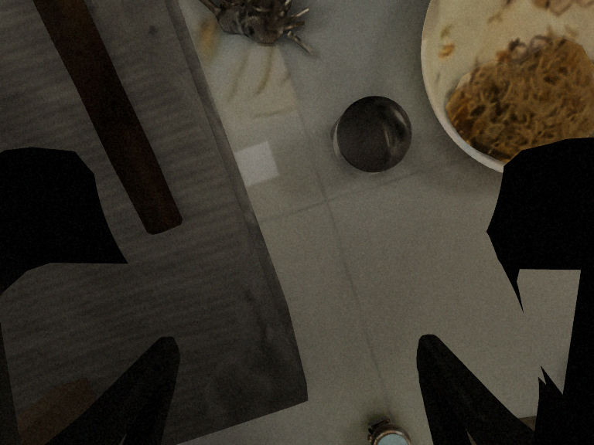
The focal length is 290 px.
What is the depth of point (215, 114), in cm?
29.2
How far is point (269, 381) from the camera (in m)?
0.312
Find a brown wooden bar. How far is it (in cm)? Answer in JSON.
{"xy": [89, 68], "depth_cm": 25.2}
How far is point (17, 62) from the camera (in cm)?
28.4
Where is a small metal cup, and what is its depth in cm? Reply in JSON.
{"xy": [381, 127], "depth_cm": 28.6}
